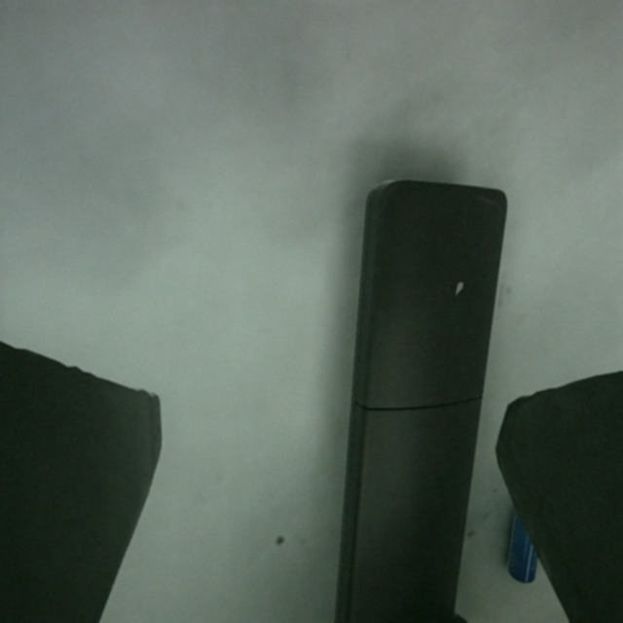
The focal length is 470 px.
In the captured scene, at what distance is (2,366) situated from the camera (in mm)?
35

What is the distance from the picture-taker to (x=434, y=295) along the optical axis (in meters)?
0.11

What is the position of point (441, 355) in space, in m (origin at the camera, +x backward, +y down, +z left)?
(-0.118, 0.011, -0.033)

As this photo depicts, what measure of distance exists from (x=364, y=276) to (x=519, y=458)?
0.187ft

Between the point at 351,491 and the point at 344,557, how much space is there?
2.1 cm

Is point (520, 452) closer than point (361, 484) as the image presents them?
Yes

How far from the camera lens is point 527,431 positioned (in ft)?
0.22

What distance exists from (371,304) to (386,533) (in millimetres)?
63

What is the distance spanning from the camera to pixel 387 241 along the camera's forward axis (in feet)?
0.36

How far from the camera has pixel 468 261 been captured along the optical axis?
116mm

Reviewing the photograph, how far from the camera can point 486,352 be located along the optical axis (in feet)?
0.42

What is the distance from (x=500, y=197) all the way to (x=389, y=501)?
8.4 centimetres

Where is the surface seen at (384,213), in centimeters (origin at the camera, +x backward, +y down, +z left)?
(-10.8, -2.3, -1.7)

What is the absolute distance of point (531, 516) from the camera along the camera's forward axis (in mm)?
67

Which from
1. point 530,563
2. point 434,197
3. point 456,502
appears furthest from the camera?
point 530,563

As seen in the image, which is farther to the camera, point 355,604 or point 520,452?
point 355,604

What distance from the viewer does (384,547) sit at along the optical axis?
12.5 centimetres
